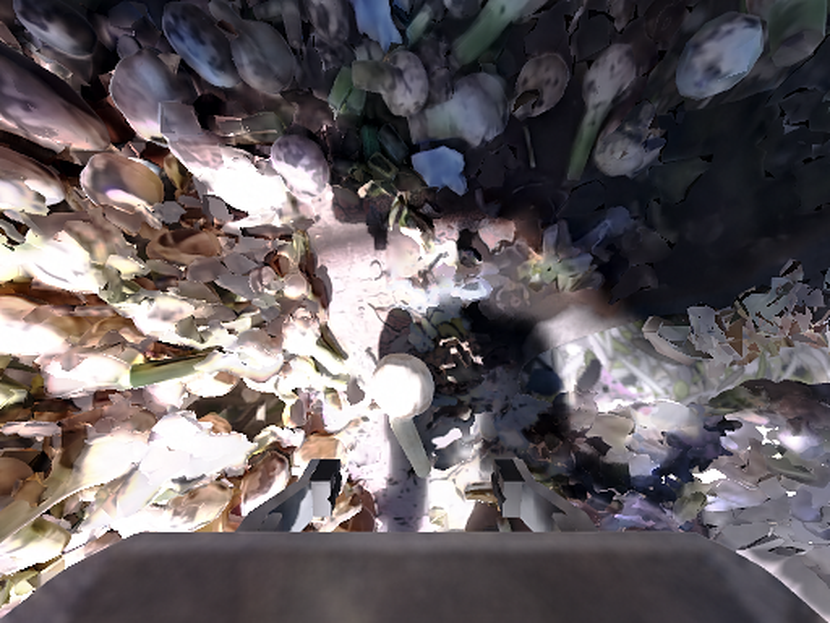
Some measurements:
(1) What's the approach distance from the fingertips to point 466,72?
Solution: about 149 mm
(2) how far is the garlic bulb at 265,68 in front of gripper along the direction its pointing
Solution: about 129 mm
(3) How deep is point 482,0 relative to the fingertips, in the gripper's pointing direction?
Solution: about 138 mm
(4) Left or right: where is the garlic bulb at 265,68 relative to the jaws?
Solution: left
(5) How far must the end effector move forward until its tips are level with point 568,406?
Solution: about 142 mm
(6) In this picture, point 568,406 is left of the gripper or right?
Solution: right
